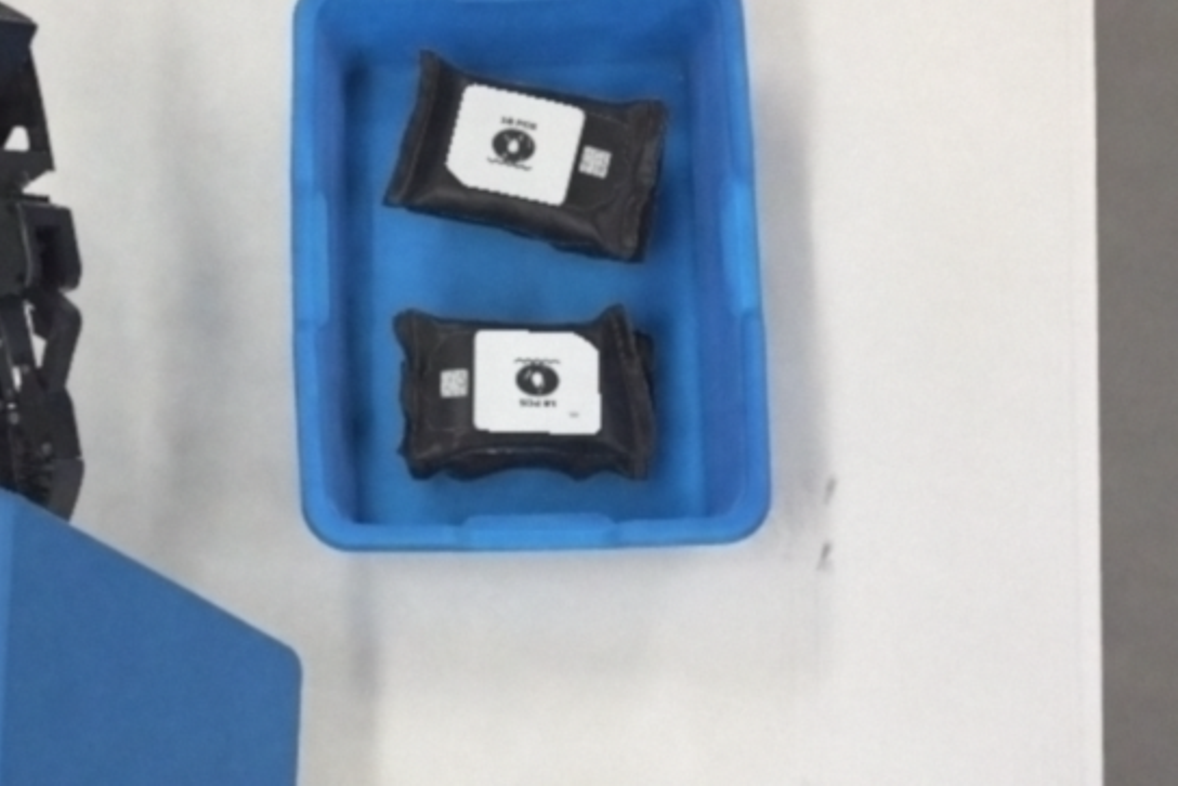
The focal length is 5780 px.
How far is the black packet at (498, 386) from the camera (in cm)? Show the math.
Real span ≈ 12.8 cm
Opposite edges: (398, 389), (644, 384)
Span in pixels = √((644 − 398)² + (389 − 384)²) = 246 px
Depth = focal length × real span ÷ span in pixels = 5780 × 12.8 ÷ 246 = 300.7 cm
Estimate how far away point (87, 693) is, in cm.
270.1
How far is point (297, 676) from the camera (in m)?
2.876
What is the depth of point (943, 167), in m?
3.083
